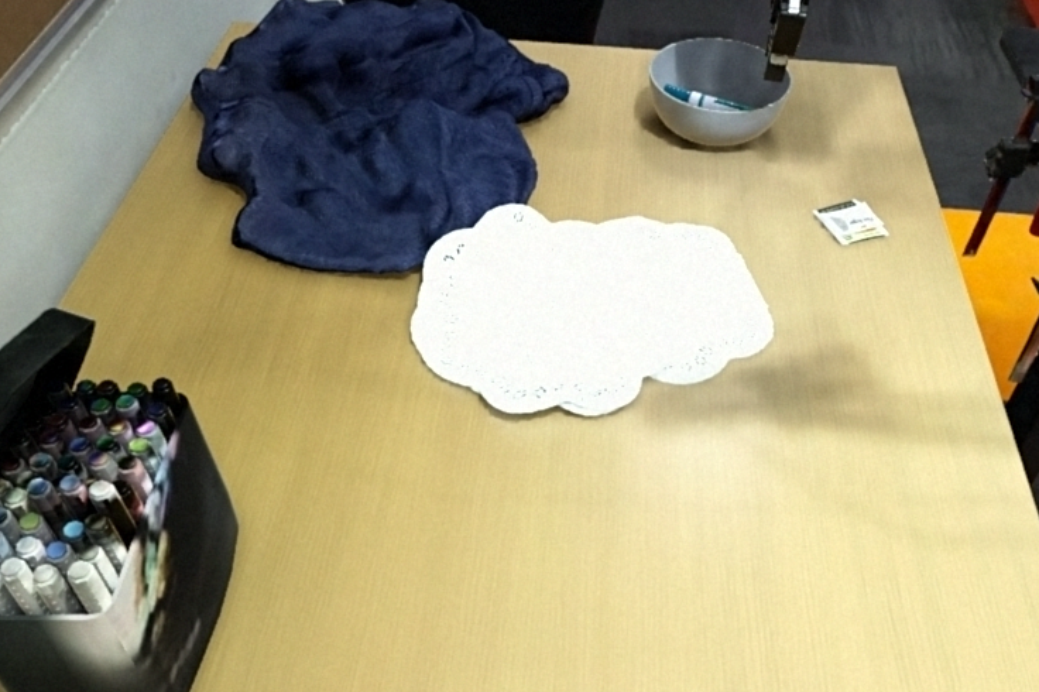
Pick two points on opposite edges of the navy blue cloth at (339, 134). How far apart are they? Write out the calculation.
Actual size ≈ 36.0 cm
Endpoints: (202, 131), (523, 138)
Size in pixels = √((523 − 202)² + (138 − 131)²) = 321 px
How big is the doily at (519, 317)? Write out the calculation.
Actual size ≈ 25.2 cm
Endpoints: (419, 297), (674, 349)
Size in pixels = √((674 − 419)² + (349 − 297)²) = 260 px
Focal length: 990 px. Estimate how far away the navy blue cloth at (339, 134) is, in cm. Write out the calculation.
Distance from the camera = focal length × actual size ÷ size in pixels = 990 × 36.0 ÷ 321 = 111.0 cm
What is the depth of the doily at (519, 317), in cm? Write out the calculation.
Distance from the camera = focal length × actual size ÷ size in pixels = 990 × 25.2 ÷ 260 = 96.0 cm
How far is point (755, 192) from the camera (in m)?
1.14
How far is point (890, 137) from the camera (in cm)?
122.8
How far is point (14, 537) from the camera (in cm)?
59.9
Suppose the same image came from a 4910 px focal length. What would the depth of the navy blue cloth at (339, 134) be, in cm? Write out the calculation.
Distance from the camera = focal length × actual size ÷ size in pixels = 4910 × 36.0 ÷ 321 = 550.7 cm
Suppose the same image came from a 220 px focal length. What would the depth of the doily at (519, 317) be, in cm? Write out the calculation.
Distance from the camera = focal length × actual size ÷ size in pixels = 220 × 25.2 ÷ 260 = 21.3 cm
